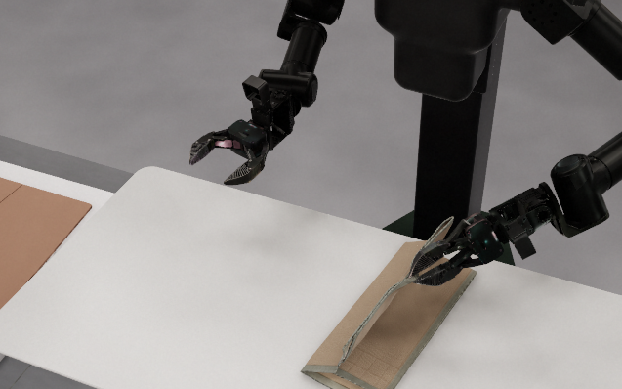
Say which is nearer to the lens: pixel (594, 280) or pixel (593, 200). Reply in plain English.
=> Pixel (593, 200) is in front.
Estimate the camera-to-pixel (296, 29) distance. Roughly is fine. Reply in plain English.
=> Somewhere near 7 feet.
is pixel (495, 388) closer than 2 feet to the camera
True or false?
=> False.
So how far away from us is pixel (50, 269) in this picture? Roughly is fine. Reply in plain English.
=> Roughly 6 feet.
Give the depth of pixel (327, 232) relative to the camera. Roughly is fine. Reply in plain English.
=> Roughly 6 feet from the viewpoint.
